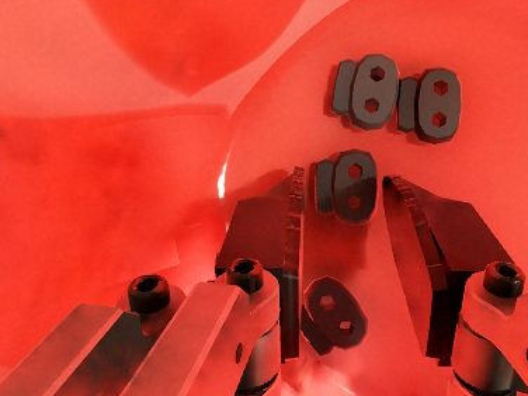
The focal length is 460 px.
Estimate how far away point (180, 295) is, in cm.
6.6
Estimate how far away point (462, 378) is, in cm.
7.2
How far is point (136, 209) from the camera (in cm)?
12.1
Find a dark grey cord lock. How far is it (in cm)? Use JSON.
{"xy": [330, 173], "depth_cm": 13.3}
